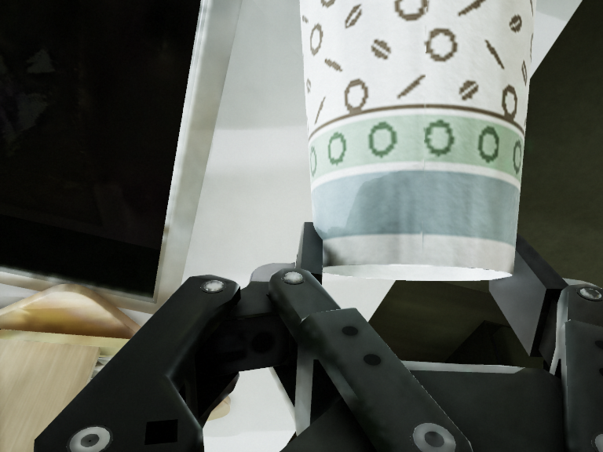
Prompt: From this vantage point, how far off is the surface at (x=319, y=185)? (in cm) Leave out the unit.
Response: 15

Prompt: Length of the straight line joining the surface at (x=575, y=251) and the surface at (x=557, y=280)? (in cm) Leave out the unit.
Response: 162

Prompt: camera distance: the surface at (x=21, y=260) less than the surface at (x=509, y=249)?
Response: No.

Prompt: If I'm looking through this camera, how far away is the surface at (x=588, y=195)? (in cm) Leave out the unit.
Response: 140

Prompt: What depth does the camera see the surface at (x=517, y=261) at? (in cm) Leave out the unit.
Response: 15

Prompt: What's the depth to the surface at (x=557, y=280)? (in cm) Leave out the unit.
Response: 13

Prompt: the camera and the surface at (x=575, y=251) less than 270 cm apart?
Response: Yes.

